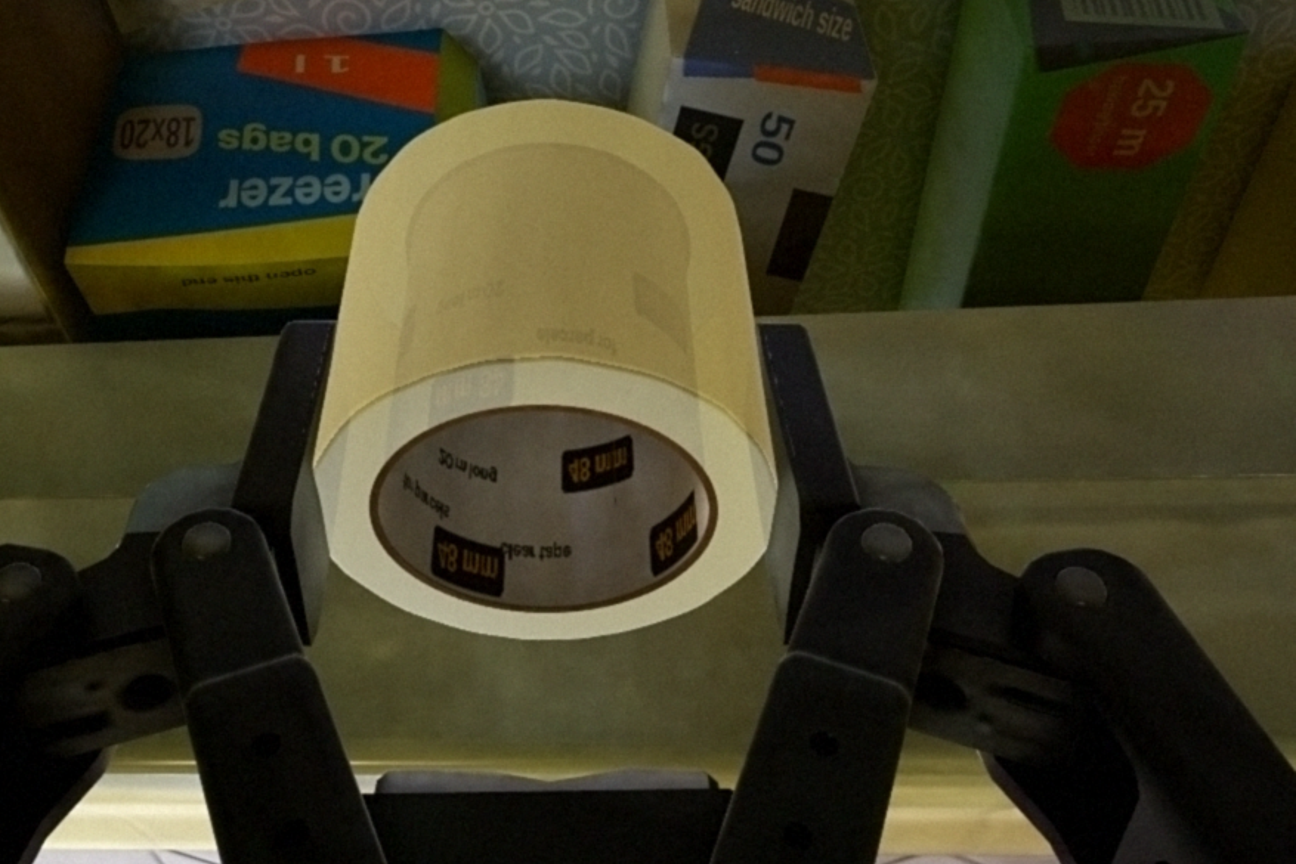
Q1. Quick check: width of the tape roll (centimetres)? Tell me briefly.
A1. I'd put it at 5.3cm.

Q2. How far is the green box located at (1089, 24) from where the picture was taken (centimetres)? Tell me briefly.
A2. Approximately 29.0cm.

